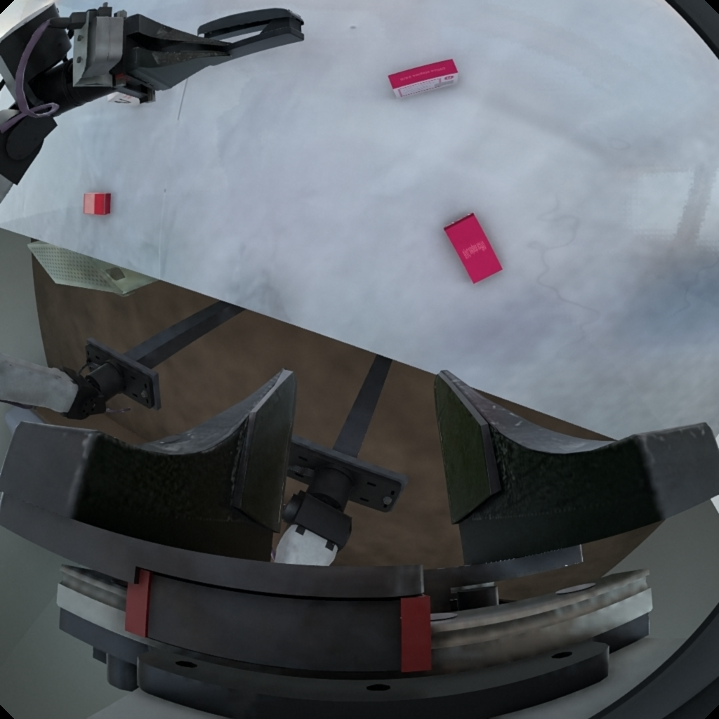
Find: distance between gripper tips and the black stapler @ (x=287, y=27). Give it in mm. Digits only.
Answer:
322
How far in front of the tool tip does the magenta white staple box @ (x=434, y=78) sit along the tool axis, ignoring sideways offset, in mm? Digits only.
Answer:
282
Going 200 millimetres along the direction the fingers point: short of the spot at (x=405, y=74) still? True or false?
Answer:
True
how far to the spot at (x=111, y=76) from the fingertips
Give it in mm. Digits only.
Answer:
326
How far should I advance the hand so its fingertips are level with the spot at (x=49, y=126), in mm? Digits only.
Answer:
200
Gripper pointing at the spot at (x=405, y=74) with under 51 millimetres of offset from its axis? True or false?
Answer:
False
